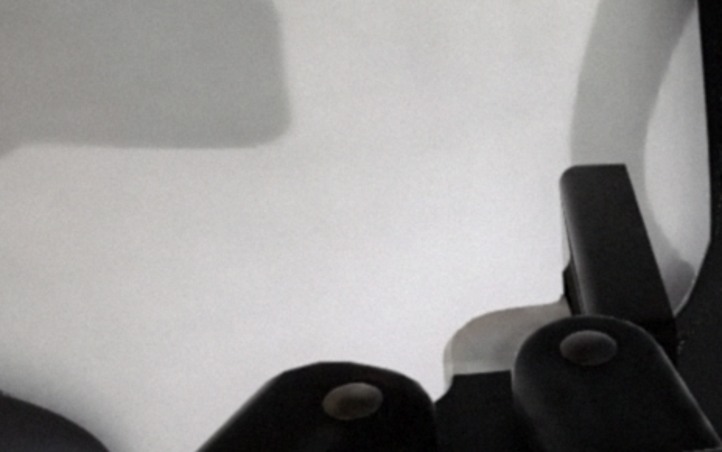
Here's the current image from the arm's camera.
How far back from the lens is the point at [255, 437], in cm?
11.8 cm
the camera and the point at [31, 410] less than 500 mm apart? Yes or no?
yes
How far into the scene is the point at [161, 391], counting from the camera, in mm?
235 mm
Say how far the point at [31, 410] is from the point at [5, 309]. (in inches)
0.6 in
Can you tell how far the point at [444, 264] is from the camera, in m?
0.225 m
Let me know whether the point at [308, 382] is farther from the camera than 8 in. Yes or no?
no
